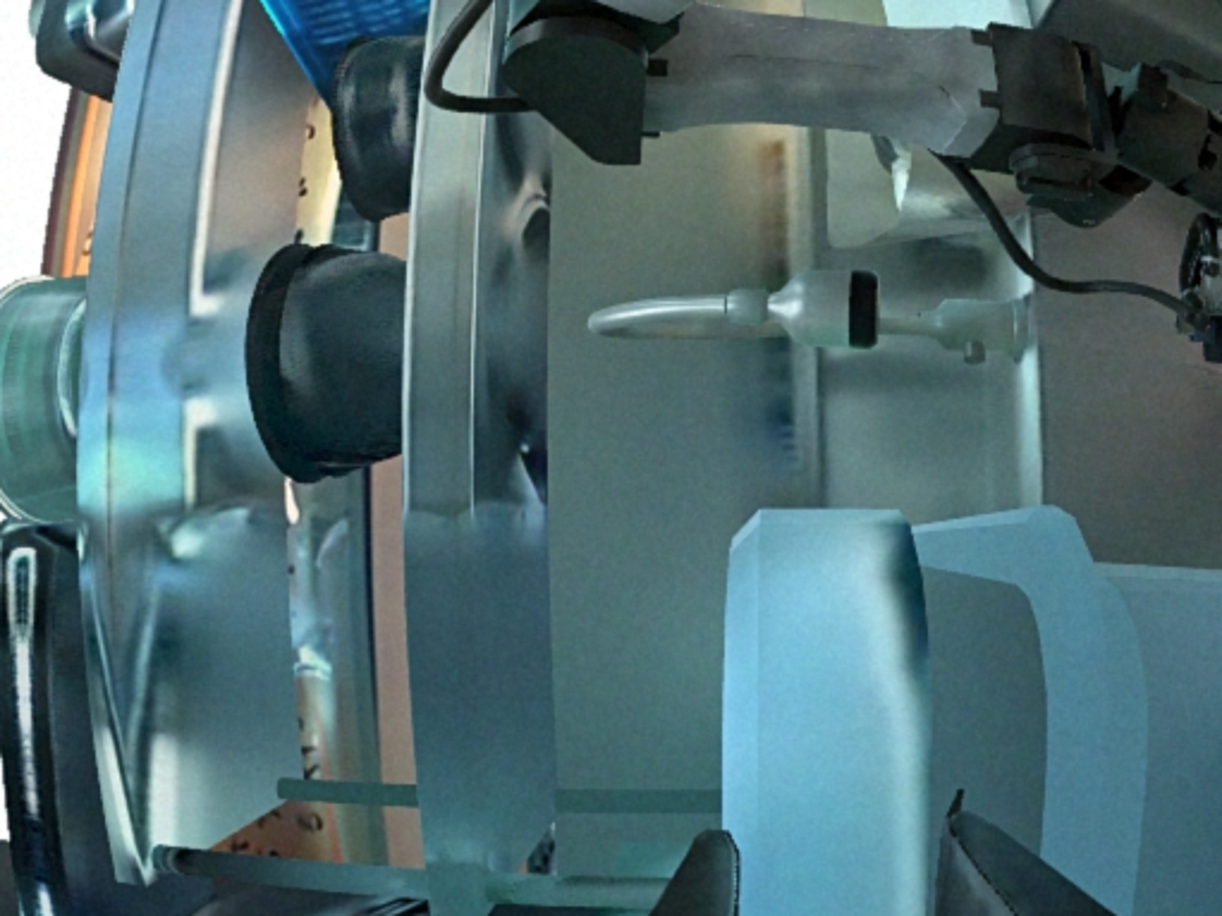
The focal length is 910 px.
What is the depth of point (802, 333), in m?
0.460
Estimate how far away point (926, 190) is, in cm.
59.9
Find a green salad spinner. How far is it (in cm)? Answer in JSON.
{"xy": [20, 410], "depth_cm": 54.8}
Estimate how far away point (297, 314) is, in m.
0.560
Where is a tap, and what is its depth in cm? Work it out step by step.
Location: (811, 300)
Edge pixels: (806, 346), (812, 270)
Span in the image = sqrt((812 - 806)^2 + (346 - 270)^2) = 76 px
Physical span: about 4.0 cm
Depth = focal length * physical span / span in the image = 910 * 4.0 / 76 = 47.9 cm
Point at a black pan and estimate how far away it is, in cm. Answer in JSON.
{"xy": [269, 302], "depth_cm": 55.9}
